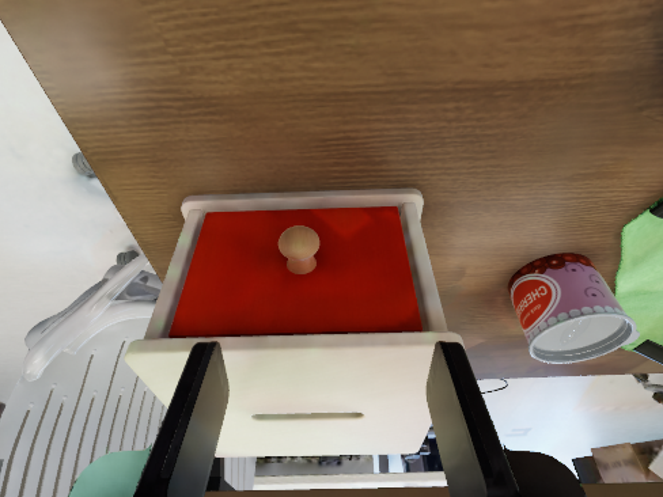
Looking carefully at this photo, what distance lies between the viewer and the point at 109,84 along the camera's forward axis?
185mm

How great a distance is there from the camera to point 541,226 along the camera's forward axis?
25.9 cm

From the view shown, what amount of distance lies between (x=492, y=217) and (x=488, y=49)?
0.109 m

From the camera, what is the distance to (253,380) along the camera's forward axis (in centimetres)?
18.2

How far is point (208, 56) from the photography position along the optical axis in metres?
0.176

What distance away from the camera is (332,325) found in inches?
6.90

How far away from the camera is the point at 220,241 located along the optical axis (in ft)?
0.704

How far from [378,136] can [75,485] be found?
0.616 ft

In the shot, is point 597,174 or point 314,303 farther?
point 597,174

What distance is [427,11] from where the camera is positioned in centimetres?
16.5

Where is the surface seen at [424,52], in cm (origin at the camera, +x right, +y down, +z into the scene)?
(4.2, -9.0, 17.7)

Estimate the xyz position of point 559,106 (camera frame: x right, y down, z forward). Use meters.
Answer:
(0.116, -0.072, 0.198)

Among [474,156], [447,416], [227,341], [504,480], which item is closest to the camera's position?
[504,480]

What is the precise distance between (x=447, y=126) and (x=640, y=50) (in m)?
0.088

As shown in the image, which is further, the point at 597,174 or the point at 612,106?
the point at 597,174

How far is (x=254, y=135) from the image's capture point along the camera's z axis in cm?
20.6

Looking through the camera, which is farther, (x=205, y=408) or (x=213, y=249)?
(x=213, y=249)

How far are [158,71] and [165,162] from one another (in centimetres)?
5.2

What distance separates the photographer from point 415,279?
0.658 ft

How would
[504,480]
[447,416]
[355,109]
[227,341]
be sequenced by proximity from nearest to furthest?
1. [504,480]
2. [447,416]
3. [227,341]
4. [355,109]

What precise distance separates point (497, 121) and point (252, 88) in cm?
12.7

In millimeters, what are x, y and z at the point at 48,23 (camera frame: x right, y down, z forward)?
(-123, -97, 165)

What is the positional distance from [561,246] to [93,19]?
0.303m
